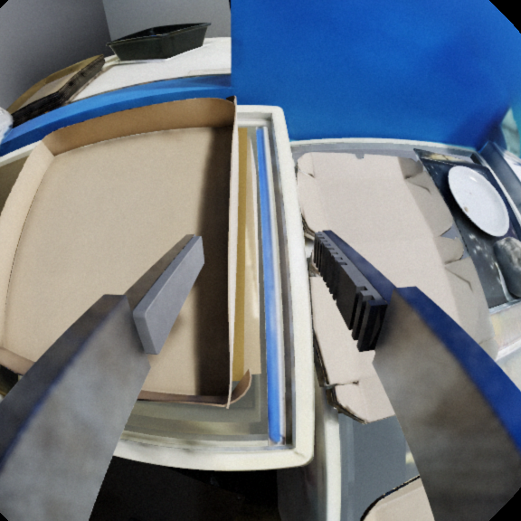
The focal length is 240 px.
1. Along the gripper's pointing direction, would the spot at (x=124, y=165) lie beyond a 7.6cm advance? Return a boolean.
true
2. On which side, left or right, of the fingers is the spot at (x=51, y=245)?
left
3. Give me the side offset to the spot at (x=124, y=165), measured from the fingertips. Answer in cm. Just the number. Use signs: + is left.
+16.3
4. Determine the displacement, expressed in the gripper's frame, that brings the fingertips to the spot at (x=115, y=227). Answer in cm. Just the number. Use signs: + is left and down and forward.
(+14.9, +2.2, +13.1)
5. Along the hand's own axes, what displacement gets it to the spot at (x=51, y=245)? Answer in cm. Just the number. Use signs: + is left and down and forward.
(+24.4, +3.6, +11.7)
